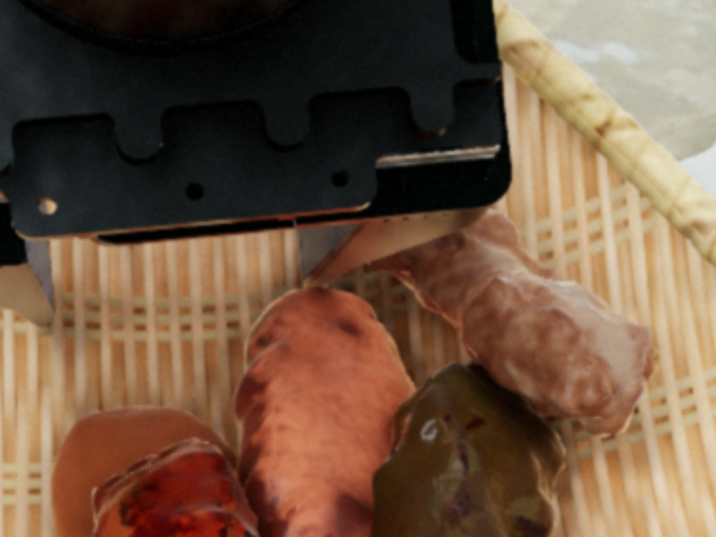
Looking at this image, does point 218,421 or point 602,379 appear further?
point 218,421

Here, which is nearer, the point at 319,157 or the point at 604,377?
the point at 319,157

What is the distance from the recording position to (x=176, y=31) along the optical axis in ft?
1.19

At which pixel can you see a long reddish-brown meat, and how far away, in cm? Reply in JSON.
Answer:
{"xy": [606, 356], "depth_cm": 42.6}

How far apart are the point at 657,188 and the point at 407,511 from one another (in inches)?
3.25

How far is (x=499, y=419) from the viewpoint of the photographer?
0.43 m

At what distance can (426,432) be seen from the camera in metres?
0.42

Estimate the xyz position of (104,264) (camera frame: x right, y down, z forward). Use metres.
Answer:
(-0.044, -0.001, 0.482)

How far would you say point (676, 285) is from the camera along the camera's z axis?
460mm

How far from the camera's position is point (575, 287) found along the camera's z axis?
17.34 inches

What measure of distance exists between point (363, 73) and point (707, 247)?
98 mm

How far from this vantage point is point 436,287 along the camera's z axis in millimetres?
450

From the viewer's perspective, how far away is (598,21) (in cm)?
55.6

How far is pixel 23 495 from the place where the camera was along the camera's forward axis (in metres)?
0.45

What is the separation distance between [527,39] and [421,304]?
1.93 inches

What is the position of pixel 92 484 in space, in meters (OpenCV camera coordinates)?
(-0.041, 0.033, 0.434)

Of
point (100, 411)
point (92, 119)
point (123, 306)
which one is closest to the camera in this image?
point (92, 119)

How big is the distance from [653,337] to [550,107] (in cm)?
4.6
